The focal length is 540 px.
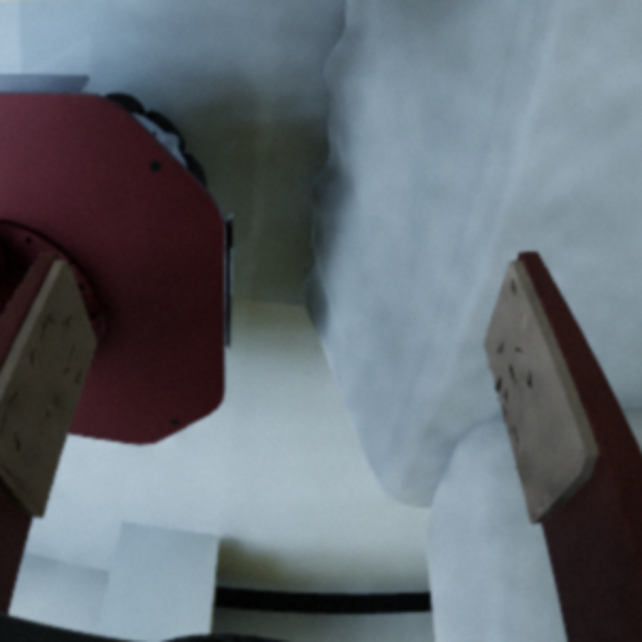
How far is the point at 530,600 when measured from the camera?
364 mm

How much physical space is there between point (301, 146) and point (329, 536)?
3.841 ft

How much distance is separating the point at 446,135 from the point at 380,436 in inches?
13.49

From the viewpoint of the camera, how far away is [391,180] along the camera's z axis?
0.505m

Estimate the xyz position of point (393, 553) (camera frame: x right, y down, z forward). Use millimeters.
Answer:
(228, 745, 1610)

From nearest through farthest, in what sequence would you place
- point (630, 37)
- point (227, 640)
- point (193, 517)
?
point (227, 640)
point (630, 37)
point (193, 517)

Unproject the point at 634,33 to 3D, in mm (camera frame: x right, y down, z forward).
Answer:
(213, -182, 280)

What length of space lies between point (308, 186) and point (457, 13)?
0.463 m

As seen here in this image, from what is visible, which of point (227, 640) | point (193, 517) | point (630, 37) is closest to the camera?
point (227, 640)

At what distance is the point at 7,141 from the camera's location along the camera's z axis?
49.6 cm

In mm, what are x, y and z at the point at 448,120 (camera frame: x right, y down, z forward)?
(103, -156, 398)

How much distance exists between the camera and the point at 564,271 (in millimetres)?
404

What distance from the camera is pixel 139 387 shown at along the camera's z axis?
73.9 centimetres

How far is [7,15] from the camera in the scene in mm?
600

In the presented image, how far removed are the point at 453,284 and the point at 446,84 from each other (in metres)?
0.163

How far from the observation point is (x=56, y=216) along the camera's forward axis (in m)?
0.559

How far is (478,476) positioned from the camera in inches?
18.52

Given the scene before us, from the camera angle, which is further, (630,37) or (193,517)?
(193,517)

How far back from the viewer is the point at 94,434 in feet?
2.674

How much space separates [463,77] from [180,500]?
1.307 metres

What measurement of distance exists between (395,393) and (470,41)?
0.349 meters
